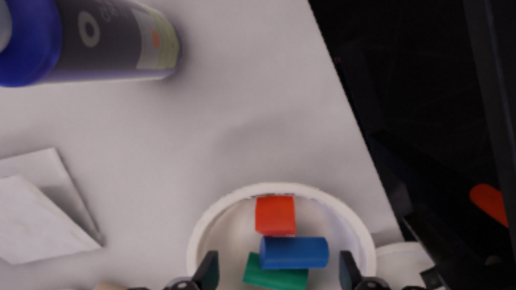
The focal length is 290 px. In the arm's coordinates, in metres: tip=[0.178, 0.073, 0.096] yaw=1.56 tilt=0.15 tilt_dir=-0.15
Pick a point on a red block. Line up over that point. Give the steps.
Red block: pixel (269, 211)
Where the gripper would land: (282, 231)
Offset right in the picture ≈ -0.010 m
Offset up in the picture ≈ 0.020 m
Picture right, in the arm's axes = (cos(yaw), sin(yaw)) = (cos(1.56), sin(1.56)) = (0.011, 1.000)
Picture up, in the arm's axes = (-sin(yaw), cos(yaw)) = (-1.000, 0.011)
Move = offset right * picture right + offset up * picture up = -0.010 * (0.011, 1.000) + 0.020 * (-1.000, 0.011) = (-0.020, -0.010) m
Target = tip + move = (0.178, 0.073) + (-0.020, -0.010) = (0.158, 0.063) m
Distance to move = sqrt((-0.020)^2 + (-0.010)^2) = 0.022 m
Lined up before moving (within 0.02 m)? 0.022 >= 0.02, so no
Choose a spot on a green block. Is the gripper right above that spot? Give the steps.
Green block: pixel (277, 280)
Where the gripper would land: (282, 231)
Offset right in the picture ≈ -0.006 m
Offset up in the picture ≈ -0.063 m
Picture right, in the arm's axes = (cos(yaw), sin(yaw)) = (cos(1.56), sin(1.56)) = (0.011, 1.000)
Picture up, in the arm's axes = (-sin(yaw), cos(yaw)) = (-1.000, 0.011)
Move = offset right * picture right + offset up * picture up = -0.006 * (0.011, 1.000) + (-0.063) * (-1.000, 0.011) = (0.063, -0.007) m
Target = tip + move = (0.178, 0.073) + (0.063, -0.007) = (0.241, 0.066) m
Distance to move = sqrt(0.063^2 + (-0.007)^2) = 0.063 m
Lined up (within 0.02 m)? 0.063 >= 0.02, so no
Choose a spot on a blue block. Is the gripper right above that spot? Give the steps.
Blue block: pixel (319, 256)
Where the gripper would land: (282, 231)
Offset right in the picture ≈ 0.031 m
Offset up in the picture ≈ -0.039 m
Picture right, in the arm's axes = (cos(yaw), sin(yaw)) = (cos(1.56), sin(1.56)) = (0.011, 1.000)
Picture up, in the arm's axes = (-sin(yaw), cos(yaw)) = (-1.000, 0.011)
Move = offset right * picture right + offset up * picture up = 0.031 * (0.011, 1.000) + (-0.039) * (-1.000, 0.011) = (0.039, 0.031) m
Target = tip + move = (0.178, 0.073) + (0.039, 0.031) = (0.217, 0.104) m
Distance to move = sqrt(0.039^2 + 0.031^2) = 0.050 m
Lined up (within 0.02 m)? 0.050 >= 0.02, so no
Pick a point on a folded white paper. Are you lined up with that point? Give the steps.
Folded white paper: pixel (3, 211)
Where the gripper would land: (282, 231)
Offset right in the picture ≈ -0.244 m
Offset up in the picture ≈ 0.002 m
Picture right, in the arm's axes = (cos(yaw), sin(yaw)) = (cos(1.56), sin(1.56)) = (0.011, 1.000)
Picture up, in the arm's axes = (-sin(yaw), cos(yaw)) = (-1.000, 0.011)
Move = offset right * picture right + offset up * picture up = -0.244 * (0.011, 1.000) + 0.002 * (-1.000, 0.011) = (-0.005, -0.244) m
Target = tip + move = (0.178, 0.073) + (-0.005, -0.244) = (0.173, -0.171) m
Distance to move = sqrt((-0.005)^2 + (-0.244)^2) = 0.244 m
Lined up (within 0.02 m)? 0.244 >= 0.02, so no
